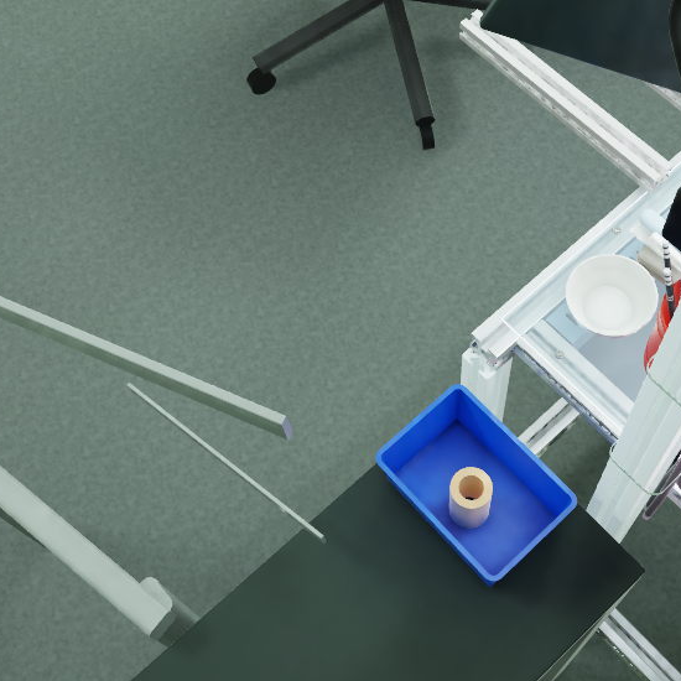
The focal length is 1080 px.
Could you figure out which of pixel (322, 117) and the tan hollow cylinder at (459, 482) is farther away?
pixel (322, 117)
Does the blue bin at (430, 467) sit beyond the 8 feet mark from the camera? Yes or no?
no
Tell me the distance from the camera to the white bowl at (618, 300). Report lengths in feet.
3.7 feet
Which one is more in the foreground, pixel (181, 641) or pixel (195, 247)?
pixel (181, 641)
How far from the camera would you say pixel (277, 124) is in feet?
7.2 feet
